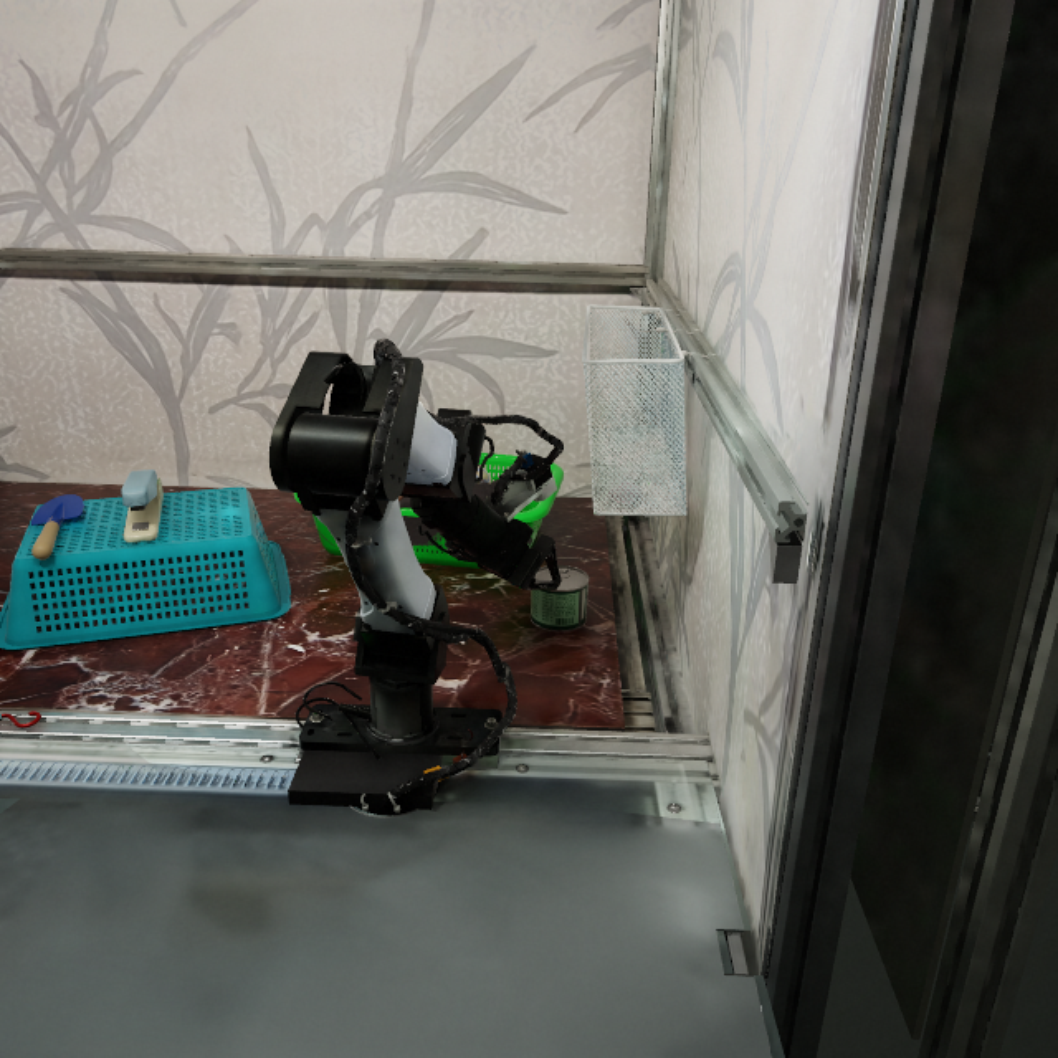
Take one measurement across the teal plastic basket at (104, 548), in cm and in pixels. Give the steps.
Real size ≈ 37.9 cm
Edge pixels: (11, 580), (280, 549)
Size in the image = √((280 - 11)² + (580 - 549)²) = 271 px
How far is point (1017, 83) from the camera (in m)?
0.646
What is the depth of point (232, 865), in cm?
83.9
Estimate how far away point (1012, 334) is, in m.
0.642
